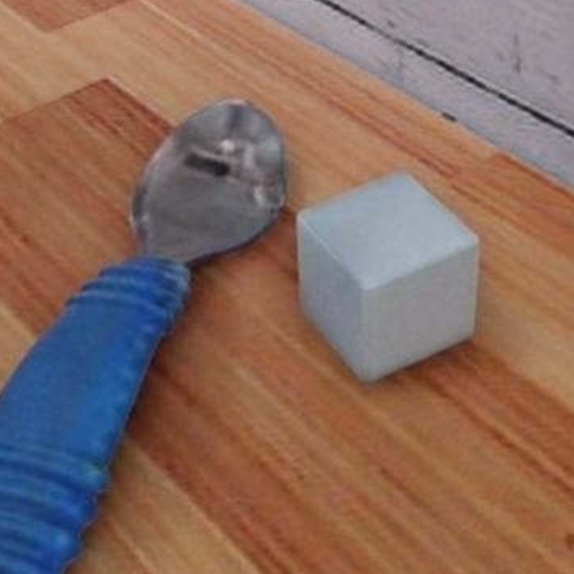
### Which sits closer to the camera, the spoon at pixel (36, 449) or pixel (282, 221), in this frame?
The spoon at pixel (36, 449)

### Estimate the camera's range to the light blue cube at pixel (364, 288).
191 mm

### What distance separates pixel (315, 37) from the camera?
298 mm

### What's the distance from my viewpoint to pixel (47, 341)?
196 mm

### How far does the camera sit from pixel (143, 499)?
191 mm

